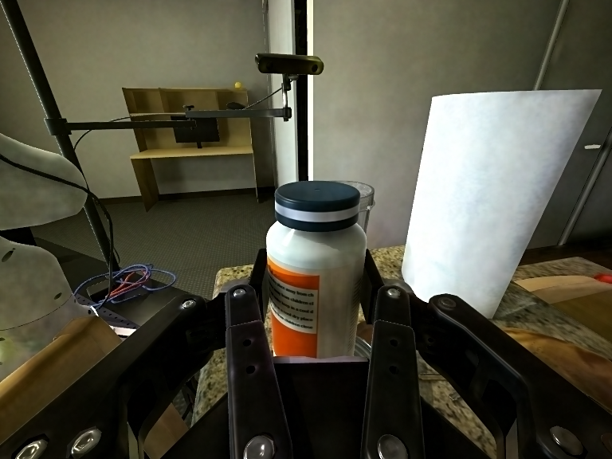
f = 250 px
**Question:** How far is the white paper towel roll seen at (480, 230) from me, looking through this camera?
**Answer:** In camera coordinates, the white paper towel roll seen at (480, 230) has a depth of 30.4 centimetres.

**Question:** What is the depth value of the point at (85, 128)?
**Answer:** The camera sees the point at (85, 128) at a depth of 67.3 centimetres.

**Question:** Can you tell how far the point at (362, 238) is from the camera?
**Answer:** The estimated depth of the point at (362, 238) from the camera is 11.7 centimetres.

